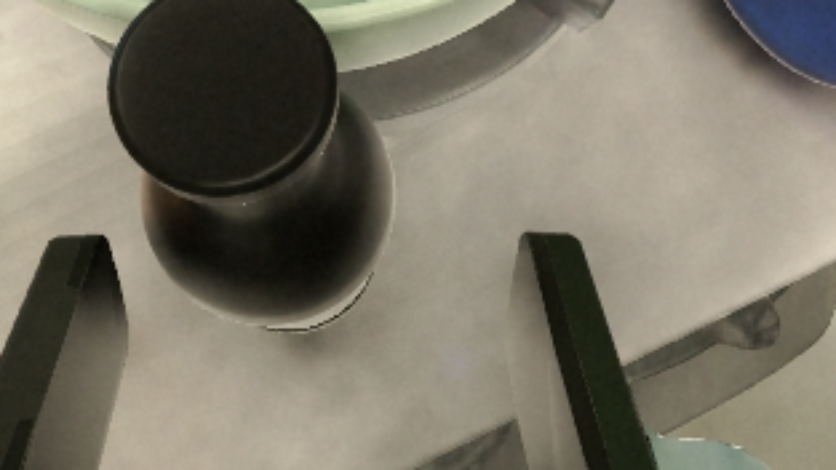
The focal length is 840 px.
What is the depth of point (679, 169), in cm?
17.1
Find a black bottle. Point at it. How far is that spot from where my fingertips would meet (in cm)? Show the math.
Where the fingertips would meet: at (320, 269), depth ≈ 11.1 cm
Black bottle: at (244, 177), depth ≈ 5.8 cm
Ahead = object depth - fingertip depth = 5.8 - 11.1 = -5.3 cm
Right of the fingertips ≈ -0.4 cm
Down from the fingertips ≈ -1.4 cm
Total distance = sqrt(ahead^2 + right^2 + down^2) = sqrt((-5.3)^2 + (-0.4)^2 + (-1.4)^2) = 5.5 cm
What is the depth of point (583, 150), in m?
0.172
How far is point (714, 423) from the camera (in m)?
1.013
